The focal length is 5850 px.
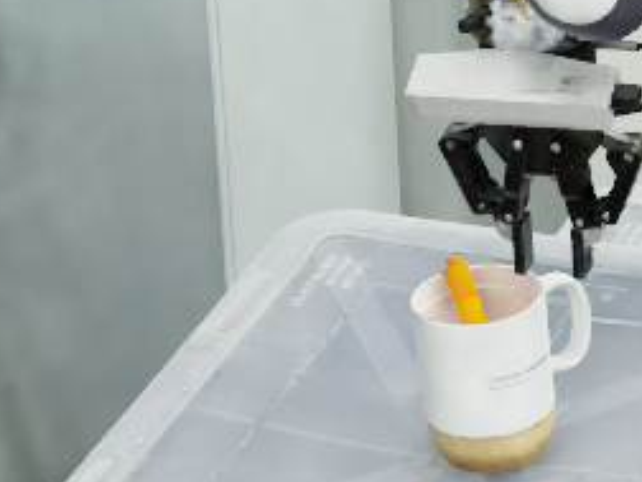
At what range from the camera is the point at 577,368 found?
13.134 ft

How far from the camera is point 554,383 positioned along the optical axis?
3985 millimetres

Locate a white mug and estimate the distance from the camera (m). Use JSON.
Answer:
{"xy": [472, 394], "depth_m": 3.850}

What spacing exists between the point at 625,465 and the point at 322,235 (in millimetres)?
392

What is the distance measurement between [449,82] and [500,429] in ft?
0.930

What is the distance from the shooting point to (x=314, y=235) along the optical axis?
13.670 ft

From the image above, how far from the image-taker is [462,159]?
12.487ft

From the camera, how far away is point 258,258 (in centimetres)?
413.8

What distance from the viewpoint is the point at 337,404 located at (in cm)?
398.3

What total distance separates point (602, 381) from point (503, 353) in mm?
163

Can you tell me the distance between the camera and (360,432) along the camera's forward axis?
3.950 m

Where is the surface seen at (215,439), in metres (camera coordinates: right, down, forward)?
(-0.071, 0.134, 3.939)

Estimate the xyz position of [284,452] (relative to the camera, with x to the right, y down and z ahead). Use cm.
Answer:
(-2.5, 14.2, 392.5)

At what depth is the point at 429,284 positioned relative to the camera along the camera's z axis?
389.1 cm
